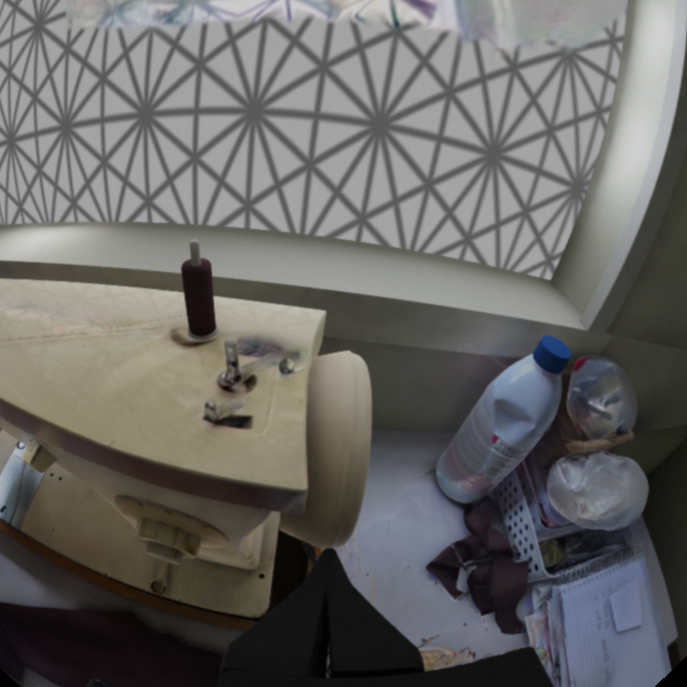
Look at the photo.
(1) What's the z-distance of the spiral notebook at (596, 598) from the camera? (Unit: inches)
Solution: Looks like 8.4 inches.
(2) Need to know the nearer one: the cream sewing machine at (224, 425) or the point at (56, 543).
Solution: The closer one is the cream sewing machine at (224, 425).
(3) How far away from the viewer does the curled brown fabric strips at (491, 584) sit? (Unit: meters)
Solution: It's roughly 0.272 meters from the lens.
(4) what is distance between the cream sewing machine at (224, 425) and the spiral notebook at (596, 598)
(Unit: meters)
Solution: Best guess: 0.425 meters.
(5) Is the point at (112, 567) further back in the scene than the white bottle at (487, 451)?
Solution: nope
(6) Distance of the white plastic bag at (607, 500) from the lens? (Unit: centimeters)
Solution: Depth: 23.4 centimeters.
